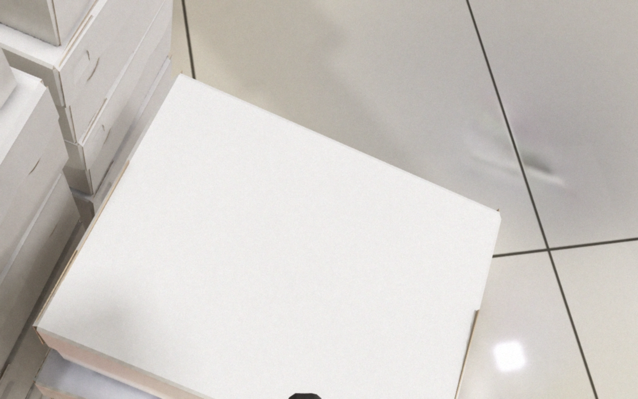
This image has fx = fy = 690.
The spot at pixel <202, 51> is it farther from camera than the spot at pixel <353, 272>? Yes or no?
Yes.
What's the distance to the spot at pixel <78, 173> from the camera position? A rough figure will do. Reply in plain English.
Maybe 14 in.
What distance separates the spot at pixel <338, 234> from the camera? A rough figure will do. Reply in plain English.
Roughly 10 in from the viewpoint.
